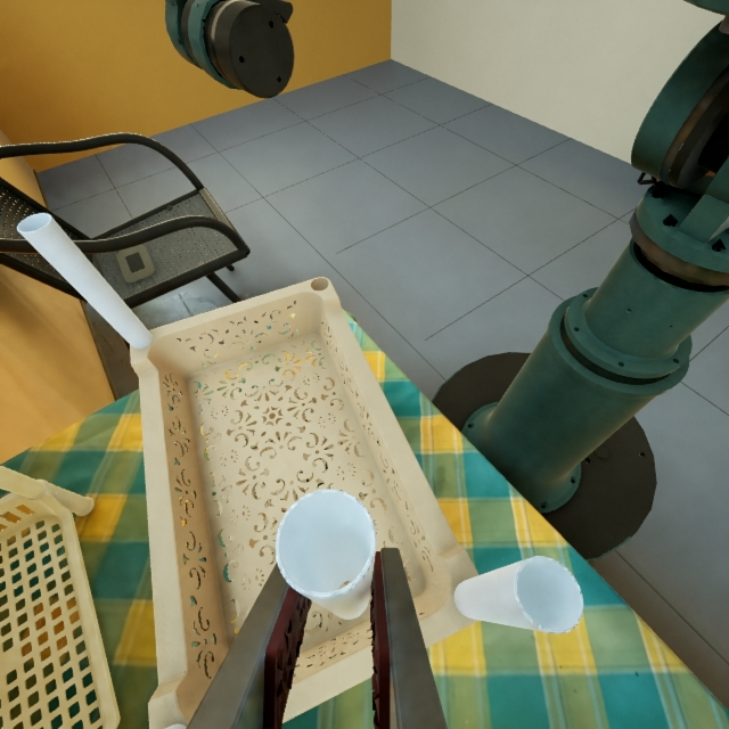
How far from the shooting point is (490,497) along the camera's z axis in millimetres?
395

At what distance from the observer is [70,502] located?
1.240ft

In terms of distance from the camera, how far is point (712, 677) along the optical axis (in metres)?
0.786

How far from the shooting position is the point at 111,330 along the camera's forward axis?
4.636 ft

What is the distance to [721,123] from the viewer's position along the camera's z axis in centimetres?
26.3

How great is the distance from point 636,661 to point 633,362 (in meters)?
0.282

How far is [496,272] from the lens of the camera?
4.918 ft

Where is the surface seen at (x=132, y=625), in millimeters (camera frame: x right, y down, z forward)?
(-218, 246, 344)

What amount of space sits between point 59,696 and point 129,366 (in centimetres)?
121.5

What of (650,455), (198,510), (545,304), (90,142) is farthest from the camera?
(545,304)

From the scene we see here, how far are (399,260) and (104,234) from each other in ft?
3.462

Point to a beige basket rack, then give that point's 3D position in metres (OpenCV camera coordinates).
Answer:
(404, 486), at (0.026, 0.079, 0.235)

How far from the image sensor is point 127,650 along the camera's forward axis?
13.15 inches

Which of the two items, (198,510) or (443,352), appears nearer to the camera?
(198,510)

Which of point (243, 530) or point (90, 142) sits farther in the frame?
point (90, 142)

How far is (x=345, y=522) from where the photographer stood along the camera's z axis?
0.282ft

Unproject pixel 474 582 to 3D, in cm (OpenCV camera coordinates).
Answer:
(4.6, 9.1, 15.3)

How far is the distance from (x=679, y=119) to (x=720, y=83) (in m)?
0.025

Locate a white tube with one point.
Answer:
[139,337]
